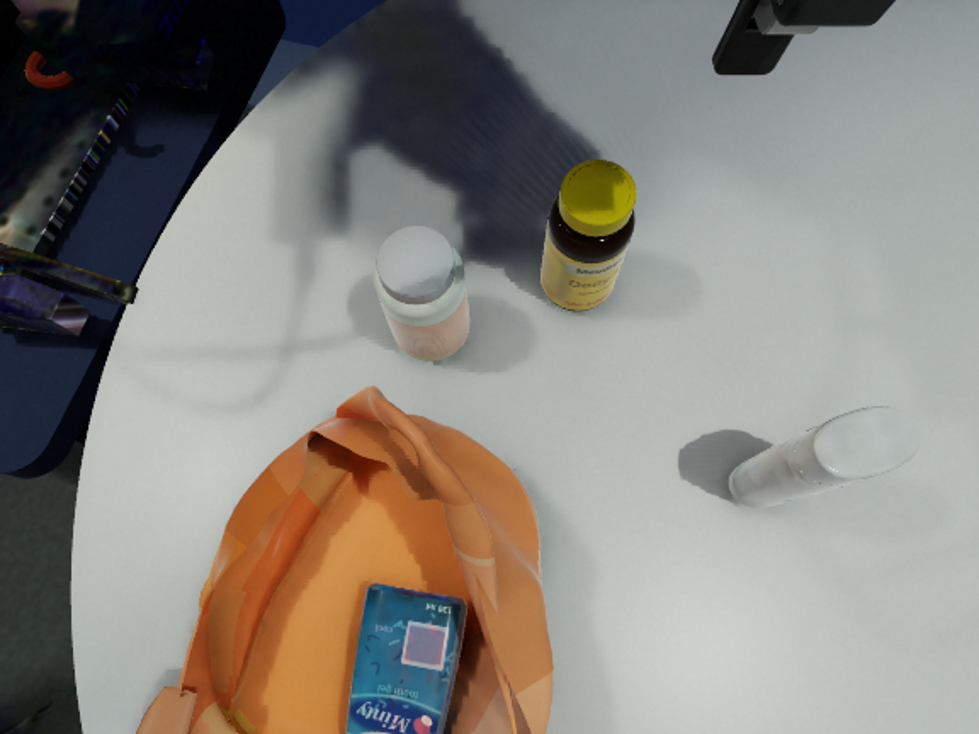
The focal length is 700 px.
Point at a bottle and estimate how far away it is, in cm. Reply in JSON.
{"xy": [441, 316], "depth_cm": 38.7}
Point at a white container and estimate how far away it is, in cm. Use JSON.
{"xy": [786, 476], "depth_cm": 33.7}
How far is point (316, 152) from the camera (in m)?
0.511
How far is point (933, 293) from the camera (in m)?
0.447
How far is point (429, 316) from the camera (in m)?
0.381
